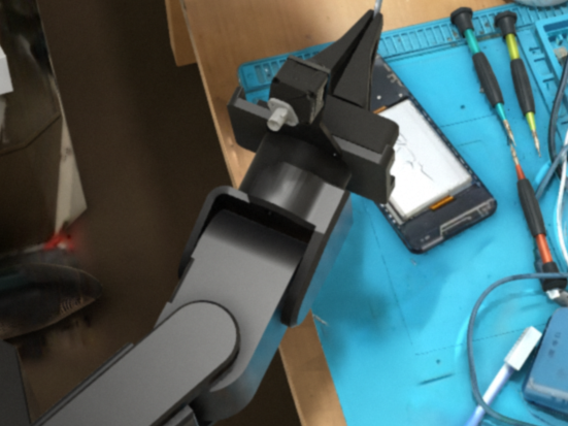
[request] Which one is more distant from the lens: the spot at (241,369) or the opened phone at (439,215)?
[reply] the opened phone at (439,215)
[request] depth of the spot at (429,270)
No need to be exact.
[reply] 1.05 m
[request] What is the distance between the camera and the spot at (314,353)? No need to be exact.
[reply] 1.03 m
